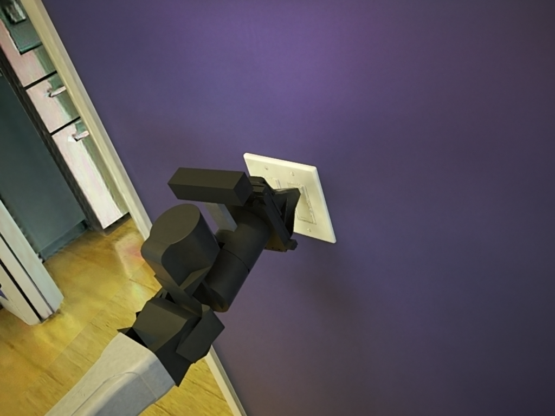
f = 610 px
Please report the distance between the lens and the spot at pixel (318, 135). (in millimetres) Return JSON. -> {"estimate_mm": 722}
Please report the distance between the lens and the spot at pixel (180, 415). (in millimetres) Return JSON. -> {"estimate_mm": 2082}
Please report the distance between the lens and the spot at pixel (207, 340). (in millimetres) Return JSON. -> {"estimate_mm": 618}
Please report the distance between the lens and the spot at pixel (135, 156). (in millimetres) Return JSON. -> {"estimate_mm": 1062}
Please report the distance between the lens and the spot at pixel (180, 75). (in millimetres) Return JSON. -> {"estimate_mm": 829}
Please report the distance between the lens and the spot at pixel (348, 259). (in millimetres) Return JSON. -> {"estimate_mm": 837}
